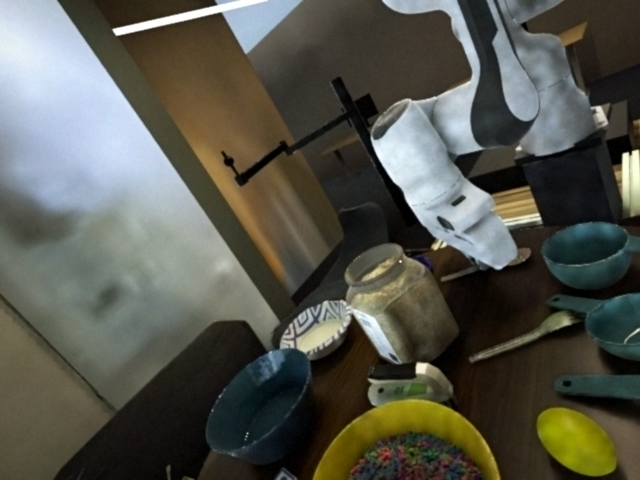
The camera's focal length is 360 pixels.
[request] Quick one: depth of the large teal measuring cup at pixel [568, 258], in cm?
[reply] 50.3 centimetres
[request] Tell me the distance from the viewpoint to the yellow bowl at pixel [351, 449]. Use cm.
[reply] 38.2 centimetres
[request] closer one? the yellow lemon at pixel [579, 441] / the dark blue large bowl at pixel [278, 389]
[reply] the yellow lemon
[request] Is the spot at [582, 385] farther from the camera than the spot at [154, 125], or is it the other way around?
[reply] the spot at [154, 125]
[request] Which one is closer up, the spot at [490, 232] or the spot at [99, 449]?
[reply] the spot at [490, 232]
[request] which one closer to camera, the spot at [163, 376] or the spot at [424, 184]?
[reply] the spot at [424, 184]
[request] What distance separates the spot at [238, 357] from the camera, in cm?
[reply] 175.0 centimetres
